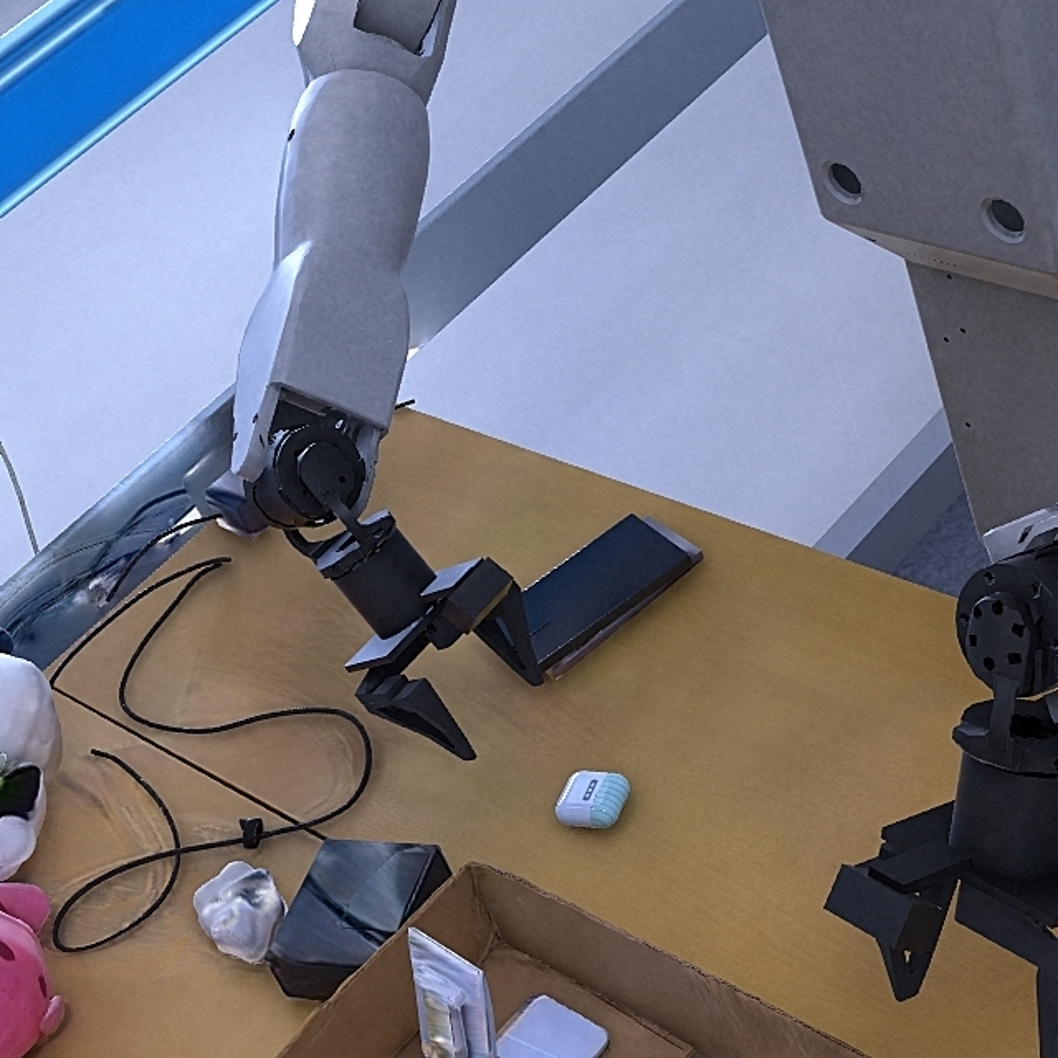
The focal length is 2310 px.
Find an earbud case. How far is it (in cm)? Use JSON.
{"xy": [599, 795], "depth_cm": 160.5}
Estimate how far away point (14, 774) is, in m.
1.750
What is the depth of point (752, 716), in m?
1.645
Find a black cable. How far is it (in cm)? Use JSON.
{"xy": [248, 834], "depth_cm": 169.3}
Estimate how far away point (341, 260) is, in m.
1.583
